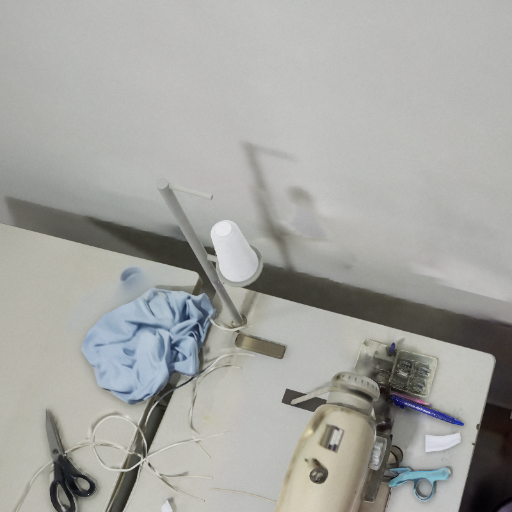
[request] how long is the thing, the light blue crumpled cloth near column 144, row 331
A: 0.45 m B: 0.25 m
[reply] B
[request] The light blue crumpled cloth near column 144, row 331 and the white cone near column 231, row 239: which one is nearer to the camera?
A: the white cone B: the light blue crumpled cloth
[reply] A
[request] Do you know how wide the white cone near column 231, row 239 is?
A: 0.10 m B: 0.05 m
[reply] B
